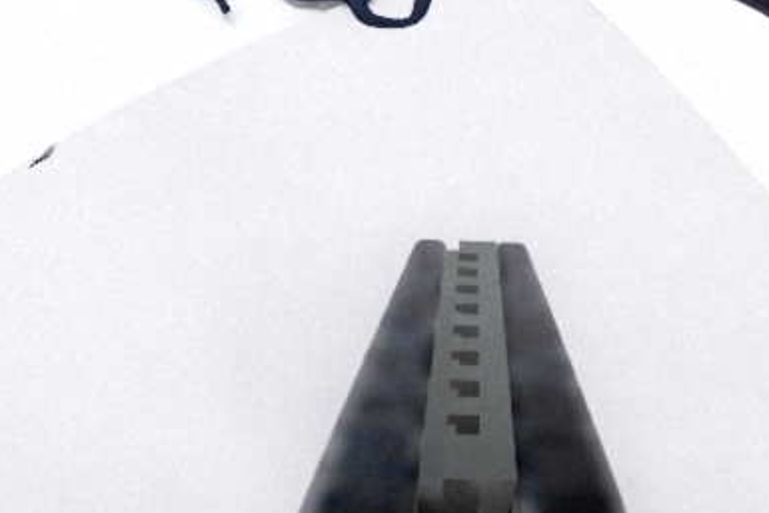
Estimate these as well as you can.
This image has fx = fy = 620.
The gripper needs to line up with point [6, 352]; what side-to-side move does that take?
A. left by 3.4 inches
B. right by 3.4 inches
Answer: A.
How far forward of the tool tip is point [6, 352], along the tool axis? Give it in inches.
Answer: 0.6 inches
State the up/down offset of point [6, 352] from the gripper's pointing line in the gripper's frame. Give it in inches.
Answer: down by 0.6 inches
